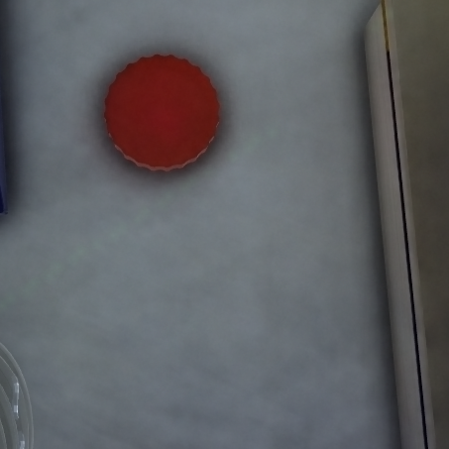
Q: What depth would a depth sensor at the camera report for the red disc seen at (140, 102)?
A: ~165mm
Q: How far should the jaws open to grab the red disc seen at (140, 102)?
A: ~32mm
